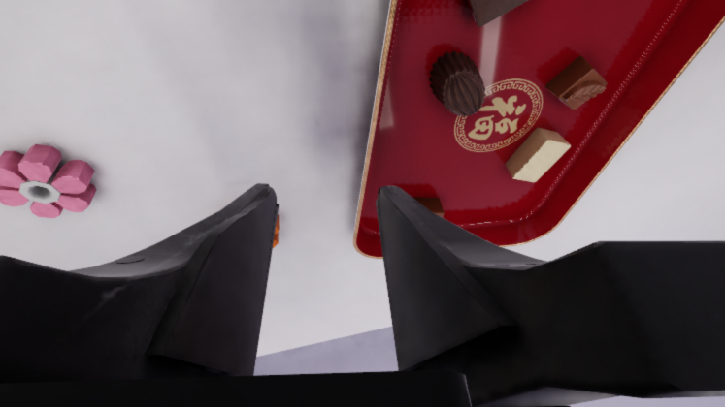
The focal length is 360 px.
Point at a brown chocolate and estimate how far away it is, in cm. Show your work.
Position in the image: (581, 88)
Edges: (562, 69), (589, 98)
Span in pixels = sqrt((589 - 562)^2 + (98 - 69)^2) = 40 px
Actual span ≈ 2.1 cm
Depth = focal length * actual span / span in pixels = 360 * 2.1 / 40 = 18.9 cm
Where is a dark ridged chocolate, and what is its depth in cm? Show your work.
Position in the image: (455, 83)
Edges: (436, 61), (481, 105)
Span in pixels = sqrt((481 - 436)^2 + (105 - 61)^2) = 63 px
Actual span ≈ 3.3 cm
Depth = focal length * actual span / span in pixels = 360 * 3.3 / 63 = 18.9 cm
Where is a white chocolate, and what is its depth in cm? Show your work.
Position in the image: (545, 145)
Edges: (512, 178), (558, 132)
Span in pixels = sqrt((558 - 512)^2 + (178 - 132)^2) = 65 px
Actual span ≈ 4.0 cm
Depth = focal length * actual span / span in pixels = 360 * 4.0 / 65 = 22.2 cm
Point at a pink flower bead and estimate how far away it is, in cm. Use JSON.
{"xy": [52, 187], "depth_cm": 18.8}
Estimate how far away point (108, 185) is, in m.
0.212
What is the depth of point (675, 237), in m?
0.394
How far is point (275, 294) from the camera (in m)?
0.336
